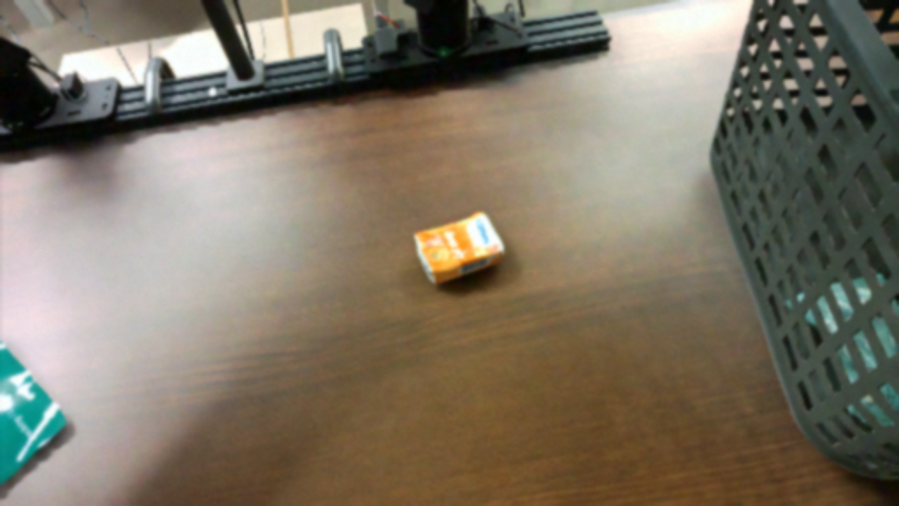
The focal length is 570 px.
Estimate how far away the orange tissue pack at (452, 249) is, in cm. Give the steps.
Actual size ≈ 7.6 cm
Endpoints: (421, 260), (496, 235)
Size in the image = √((496 - 421)² + (260 - 235)²) = 79 px
Distance = focal length · actual size / size in the image = 570 · 7.6 / 79 = 54.8 cm
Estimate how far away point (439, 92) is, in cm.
69.3
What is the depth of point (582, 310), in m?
0.524
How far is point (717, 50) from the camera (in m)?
0.704
